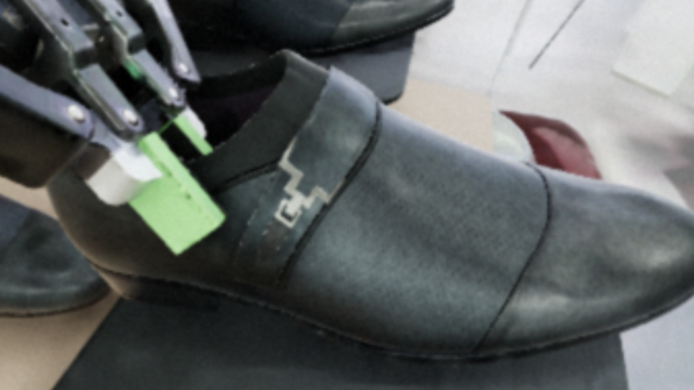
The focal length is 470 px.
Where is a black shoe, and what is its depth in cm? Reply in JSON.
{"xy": [364, 258], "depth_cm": 16.9}
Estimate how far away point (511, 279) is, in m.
0.168
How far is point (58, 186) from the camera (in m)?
0.191
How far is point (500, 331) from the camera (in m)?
0.170
